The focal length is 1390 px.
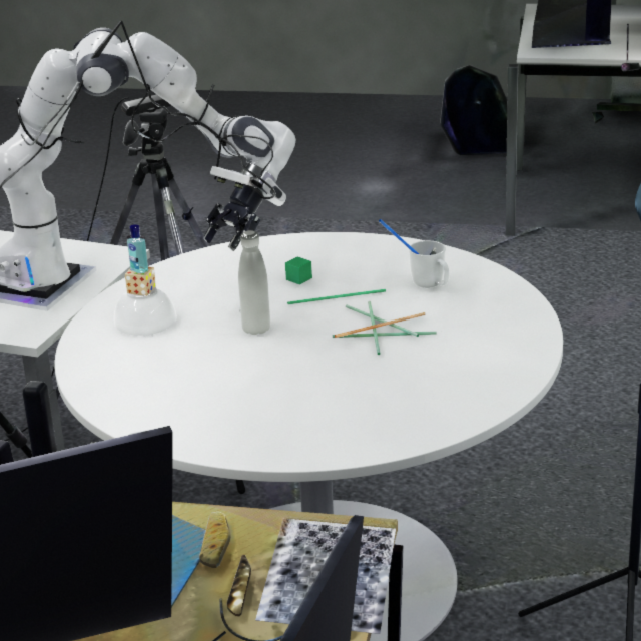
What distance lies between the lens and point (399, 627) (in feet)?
8.823

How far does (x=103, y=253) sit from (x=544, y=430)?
145.8cm

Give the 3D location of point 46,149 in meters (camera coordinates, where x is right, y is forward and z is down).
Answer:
(-0.678, 3.444, -0.423)

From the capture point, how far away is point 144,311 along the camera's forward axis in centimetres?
332.8

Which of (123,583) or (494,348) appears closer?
(123,583)

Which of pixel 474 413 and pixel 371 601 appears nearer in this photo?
pixel 371 601

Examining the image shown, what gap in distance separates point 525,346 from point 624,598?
0.782 m

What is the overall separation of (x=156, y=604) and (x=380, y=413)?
993mm

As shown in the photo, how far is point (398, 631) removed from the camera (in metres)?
2.692

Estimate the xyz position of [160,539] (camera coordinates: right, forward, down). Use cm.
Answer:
(-23.3, 202.9, 32.0)

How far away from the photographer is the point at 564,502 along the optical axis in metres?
3.911

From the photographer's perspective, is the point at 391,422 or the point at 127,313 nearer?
the point at 391,422

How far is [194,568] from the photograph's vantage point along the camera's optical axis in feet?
8.233

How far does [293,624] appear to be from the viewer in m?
1.572

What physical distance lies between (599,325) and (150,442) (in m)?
3.149

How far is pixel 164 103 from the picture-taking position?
3.958 m

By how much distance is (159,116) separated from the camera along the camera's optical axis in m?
3.922
